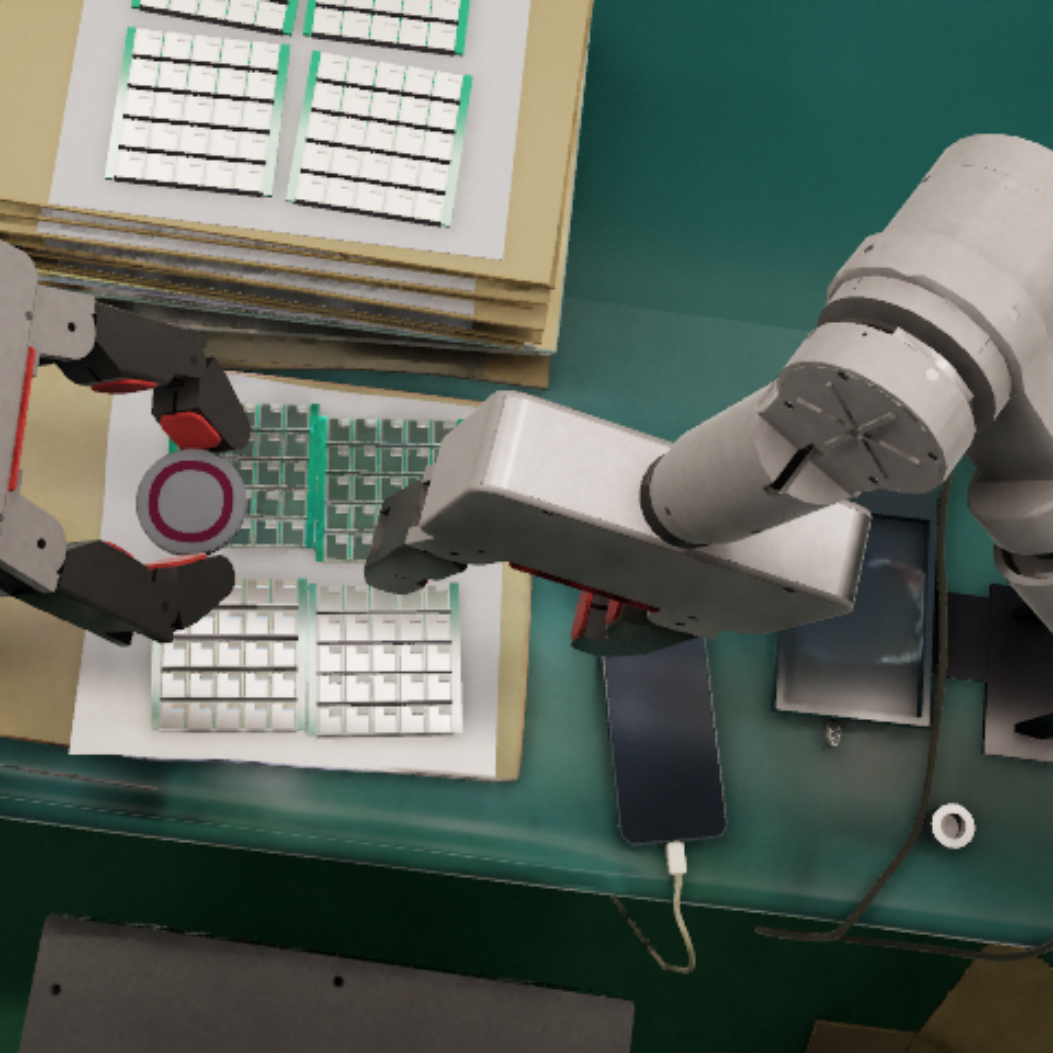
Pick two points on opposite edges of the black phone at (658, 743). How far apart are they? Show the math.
Real size ≈ 7.4 cm
Endpoints: (610, 749), (716, 736)
Apparent size = √((716 − 610)² + (749 − 736)²) = 107 px
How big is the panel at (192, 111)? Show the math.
Real size ≈ 10.3 cm
Endpoints: (116, 103), (280, 122)
Apparent size = √((280 − 116)² + (122 − 103)²) = 165 px
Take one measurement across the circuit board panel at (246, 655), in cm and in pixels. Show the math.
Real size ≈ 10.4 cm
Endpoints: (151, 655), (306, 655)
Apparent size = 306 − 151 = 155 px
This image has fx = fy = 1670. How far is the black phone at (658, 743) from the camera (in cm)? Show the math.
Depth = focal length × real size ÷ apparent size = 1670 × 7.4 ÷ 107 = 115.5 cm
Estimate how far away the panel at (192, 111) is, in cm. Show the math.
Depth = focal length × real size ÷ apparent size = 1670 × 10.3 ÷ 165 = 104.2 cm
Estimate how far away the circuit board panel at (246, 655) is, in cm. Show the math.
Depth = focal length × real size ÷ apparent size = 1670 × 10.4 ÷ 155 = 112.1 cm
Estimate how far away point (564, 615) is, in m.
1.155
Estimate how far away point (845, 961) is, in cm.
186.0
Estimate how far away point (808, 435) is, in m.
0.561
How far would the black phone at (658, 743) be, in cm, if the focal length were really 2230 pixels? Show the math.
Depth = focal length × real size ÷ apparent size = 2230 × 7.4 ÷ 107 = 154.2 cm
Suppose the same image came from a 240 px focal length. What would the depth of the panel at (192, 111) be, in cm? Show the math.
Depth = focal length × real size ÷ apparent size = 240 × 10.3 ÷ 165 = 15.0 cm
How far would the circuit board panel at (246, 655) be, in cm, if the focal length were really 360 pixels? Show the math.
Depth = focal length × real size ÷ apparent size = 360 × 10.4 ÷ 155 = 24.2 cm
